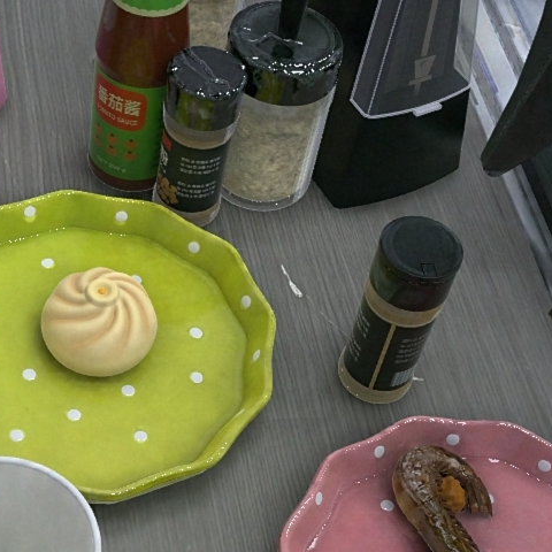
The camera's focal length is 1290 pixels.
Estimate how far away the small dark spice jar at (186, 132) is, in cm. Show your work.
Real span: about 3.7 cm
Edge pixels: (164, 128), (229, 142)
Span in the image = sqrt((229 - 164)^2 + (142 - 128)^2) = 66 px
Distance from the camera = focal length * real span / span in the image = 1290 * 3.7 / 66 = 72.3 cm
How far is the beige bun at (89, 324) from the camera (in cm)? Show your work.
Real span: about 5.9 cm
Edge pixels: (43, 337), (154, 308)
Span in the image = sqrt((154 - 43)^2 + (337 - 308)^2) = 115 px
Distance from the camera = focal length * real span / span in the image = 1290 * 5.9 / 115 = 66.2 cm
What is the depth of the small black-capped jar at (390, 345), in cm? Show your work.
Real span: about 3.7 cm
Edge pixels: (350, 330), (419, 356)
Span in the image = sqrt((419 - 350)^2 + (356 - 330)^2) = 74 px
Distance from the camera = focal length * real span / span in the image = 1290 * 3.7 / 74 = 64.5 cm
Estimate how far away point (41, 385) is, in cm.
66.1
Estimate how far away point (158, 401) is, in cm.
66.1
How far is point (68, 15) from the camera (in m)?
0.869
